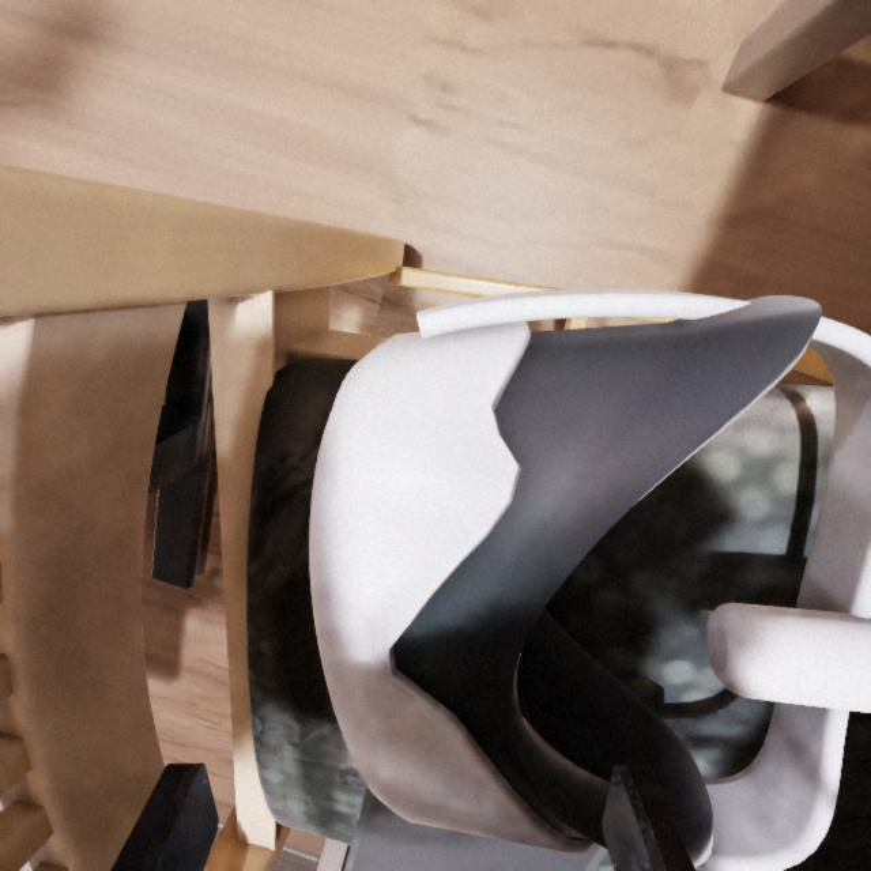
**What is the headset near (x=437, y=456)'s position relative to the fingertips, in the tool frame, in centimetres?**
right: 0.6cm, then up: 6.7cm, then forward: 1.7cm

**Which way should you move, and how far in each direction, so you point directly at pixel (x=237, y=832), in centimetres?**
left: 14.7cm, then down: 29.9cm

**How far do I shift left or right to line up with pixel (x=779, y=791), in centimetres?**
right: 13.3cm

**Give the depth of pixel (x=237, y=832) relative to the camera. In centimetres, please.**
~35.1cm

**Q: how far are the fingertips from pixel (x=677, y=640), in centimetres?**
~15.5cm

